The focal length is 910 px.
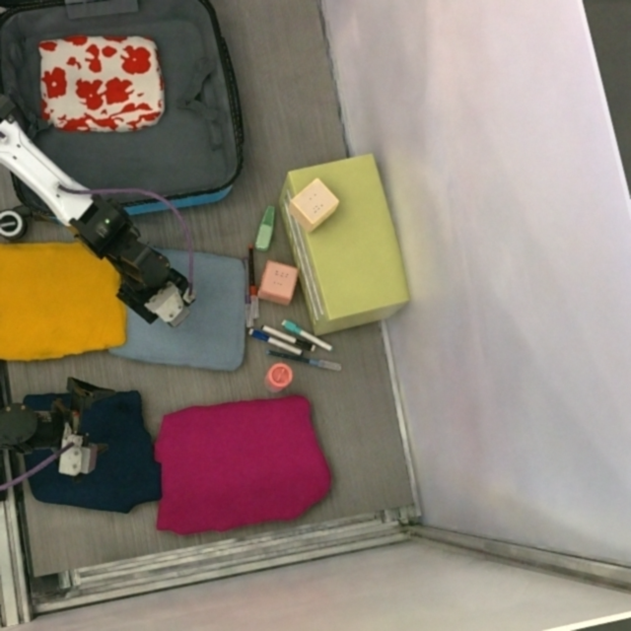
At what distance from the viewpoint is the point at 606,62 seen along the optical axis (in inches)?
111.36

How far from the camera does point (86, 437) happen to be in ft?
4.374

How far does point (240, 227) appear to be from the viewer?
179.3cm

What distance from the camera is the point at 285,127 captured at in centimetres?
184.2

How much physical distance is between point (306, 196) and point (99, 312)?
45.3 centimetres

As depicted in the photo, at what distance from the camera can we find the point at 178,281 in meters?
1.577

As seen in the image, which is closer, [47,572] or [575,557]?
[575,557]

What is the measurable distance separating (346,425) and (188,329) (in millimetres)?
353

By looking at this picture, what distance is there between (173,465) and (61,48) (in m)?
0.832

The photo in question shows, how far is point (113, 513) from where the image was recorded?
166.6 cm

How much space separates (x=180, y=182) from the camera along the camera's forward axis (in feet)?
5.811

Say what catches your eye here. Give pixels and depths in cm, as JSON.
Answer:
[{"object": "pink cube", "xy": [274, 284], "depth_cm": 172.1}, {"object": "green drawer cabinet", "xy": [342, 264], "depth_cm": 161.9}, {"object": "beige cube box", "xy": [319, 208], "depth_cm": 157.1}, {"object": "folded magenta cloth", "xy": [235, 485], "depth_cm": 167.3}]

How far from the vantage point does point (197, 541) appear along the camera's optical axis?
167.7cm

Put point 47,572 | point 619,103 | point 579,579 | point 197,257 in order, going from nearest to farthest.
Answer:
point 579,579 < point 47,572 < point 197,257 < point 619,103

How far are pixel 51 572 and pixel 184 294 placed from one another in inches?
22.51

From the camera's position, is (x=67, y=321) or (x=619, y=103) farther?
(x=619, y=103)

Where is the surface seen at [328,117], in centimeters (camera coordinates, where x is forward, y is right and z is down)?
(185.9, 2.7, -40.3)

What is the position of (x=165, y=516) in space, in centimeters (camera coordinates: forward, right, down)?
(165.0, -27.2, 36.3)
